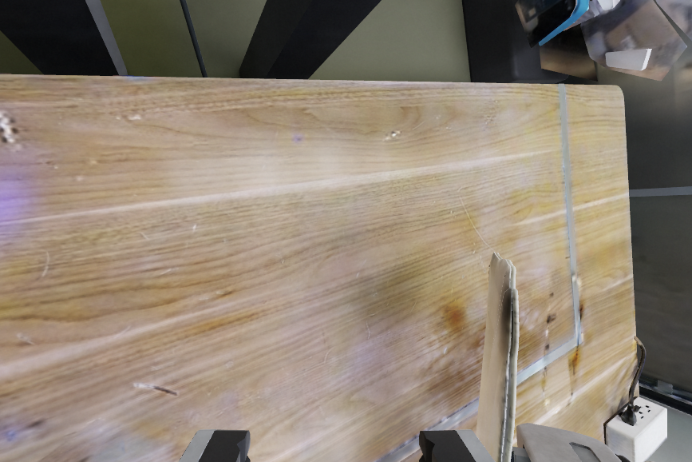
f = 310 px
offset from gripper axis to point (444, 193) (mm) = right 162; up 108
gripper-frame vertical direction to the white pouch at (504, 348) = down
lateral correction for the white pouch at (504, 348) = right
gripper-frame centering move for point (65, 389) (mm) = left 212; down 67
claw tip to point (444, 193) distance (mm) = 378
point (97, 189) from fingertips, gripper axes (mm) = left 190; up 95; forward 161
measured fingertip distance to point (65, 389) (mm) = 271
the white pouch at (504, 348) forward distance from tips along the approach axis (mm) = 127
